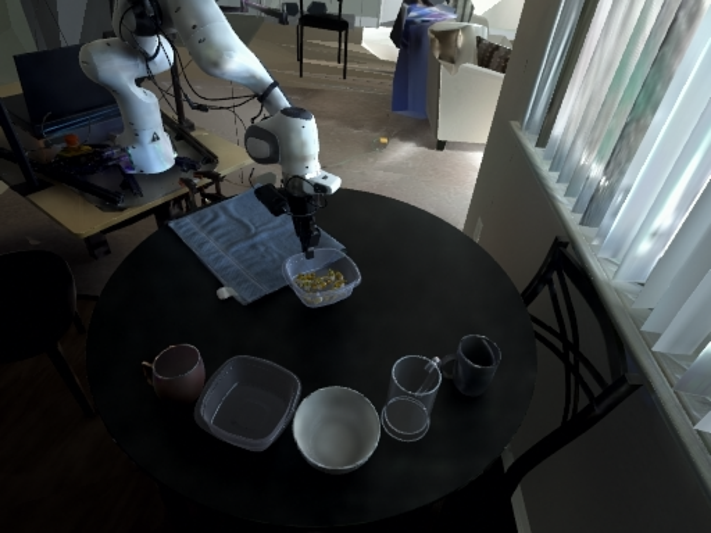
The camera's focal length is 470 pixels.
Prompt: What is the length of the clear glass mug at (414, 396) at its widest or tallest, whichever is longer?
Response: 171 millimeters

Prompt: Give your best guess for how wide the white bowl is.
Response: 154 millimeters

Prompt: The clear glass mug at (414, 396) less wide than 190 millimeters? True or false?
Response: True

Prompt: which one is more distant the clear container at (321, 261) or the grey mug at (467, 374)
Response: The clear container

Prompt: Work out how far the clear glass mug at (414, 396) is from the camera's viewpoint.
Response: 810 millimeters

Prompt: Between the white bowl and the chair at (39, 303), which is nearer the lens?
Response: The white bowl

